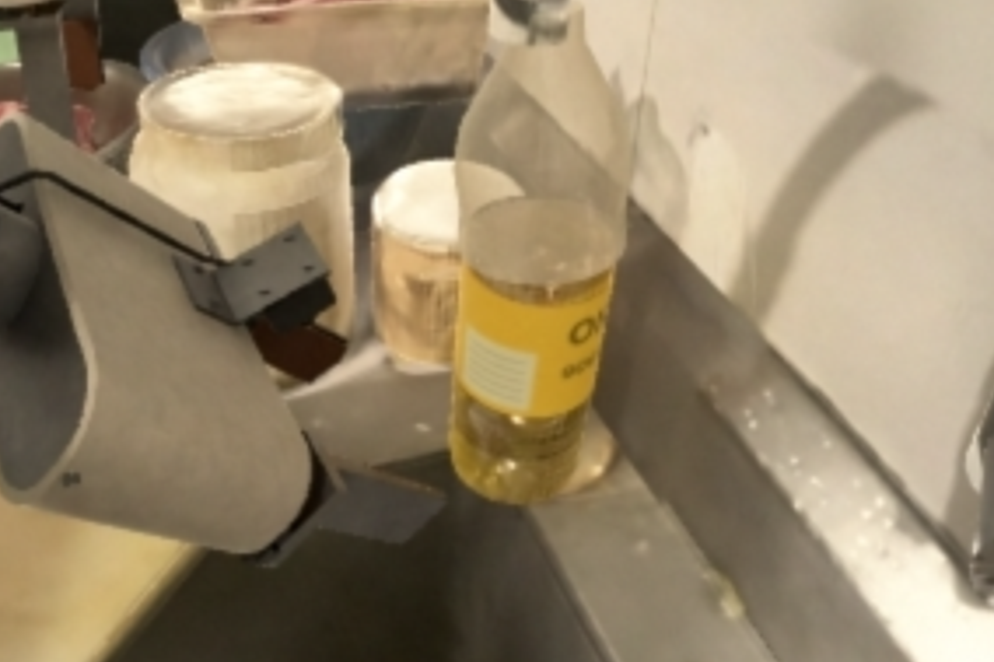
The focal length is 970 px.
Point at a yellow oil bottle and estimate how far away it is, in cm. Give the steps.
Location: (519, 401)
Edges: (459, 251), (622, 253)
Apparent size = sqrt((622 - 459)^2 + (253 - 251)^2) = 163 px
True size ≈ 6.6 cm
Depth = focal length * true size / apparent size = 970 * 6.6 / 163 = 39.3 cm
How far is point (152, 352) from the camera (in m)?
0.24
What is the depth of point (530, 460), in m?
0.44
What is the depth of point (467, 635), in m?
0.59
